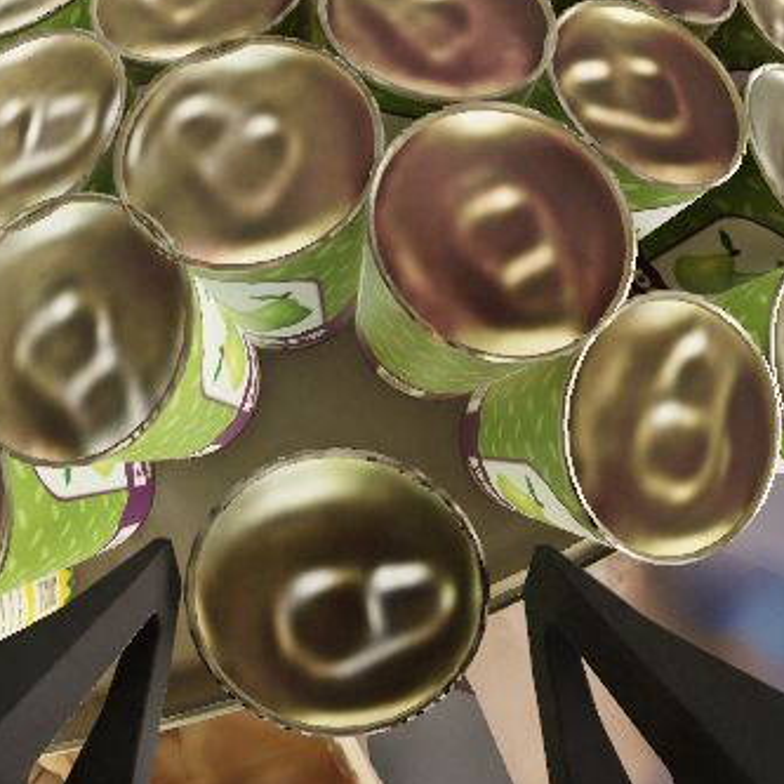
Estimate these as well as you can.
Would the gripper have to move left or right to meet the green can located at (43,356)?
left
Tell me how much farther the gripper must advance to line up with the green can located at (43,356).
16 mm
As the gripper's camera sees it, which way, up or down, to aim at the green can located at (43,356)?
up
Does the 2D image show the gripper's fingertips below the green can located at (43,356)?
yes
